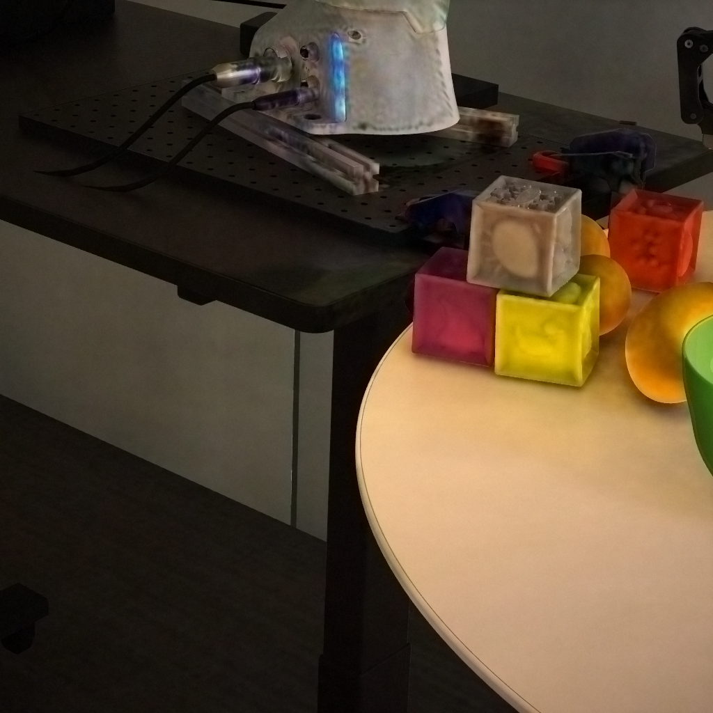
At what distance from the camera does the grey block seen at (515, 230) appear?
1083 millimeters.
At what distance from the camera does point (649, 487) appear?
989 millimeters.
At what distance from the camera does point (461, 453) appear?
1020 millimeters.
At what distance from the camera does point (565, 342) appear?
1099 millimeters.
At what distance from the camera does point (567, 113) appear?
1786 millimeters.
